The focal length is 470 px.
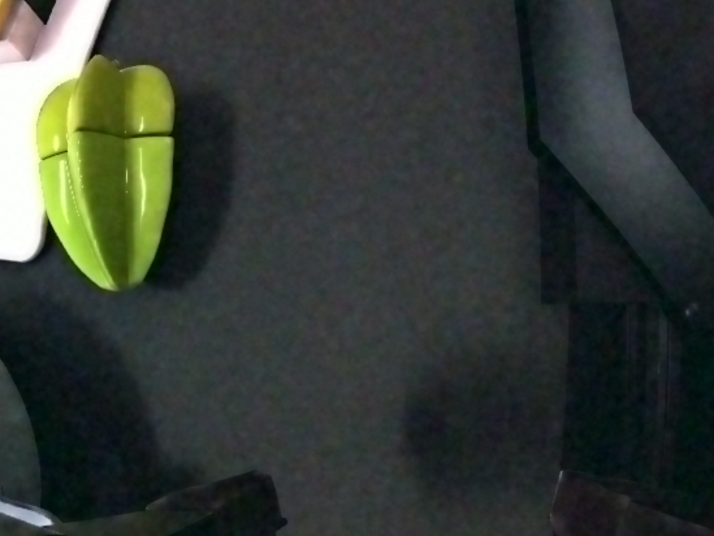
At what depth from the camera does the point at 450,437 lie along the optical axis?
0.16m

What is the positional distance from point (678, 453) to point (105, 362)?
24.9cm

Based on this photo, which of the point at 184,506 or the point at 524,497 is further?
the point at 524,497

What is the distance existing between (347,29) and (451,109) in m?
0.06

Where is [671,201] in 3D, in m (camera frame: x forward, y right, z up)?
(0.134, 0.108, 0.023)

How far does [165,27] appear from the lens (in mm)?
170

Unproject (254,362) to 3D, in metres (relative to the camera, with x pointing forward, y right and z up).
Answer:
(0.161, -0.037, -0.033)

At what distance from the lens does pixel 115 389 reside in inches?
6.14

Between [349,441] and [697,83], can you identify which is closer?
[697,83]

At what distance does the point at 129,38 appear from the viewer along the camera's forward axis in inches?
6.64

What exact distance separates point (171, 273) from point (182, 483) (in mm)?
78

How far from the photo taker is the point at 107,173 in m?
0.13

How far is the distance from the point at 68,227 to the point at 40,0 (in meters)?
0.11

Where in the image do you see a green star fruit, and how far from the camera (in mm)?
[112,229], 130 mm

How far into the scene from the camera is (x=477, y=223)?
172 mm

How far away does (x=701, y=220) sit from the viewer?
135 millimetres

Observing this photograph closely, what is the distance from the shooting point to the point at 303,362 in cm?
16.2
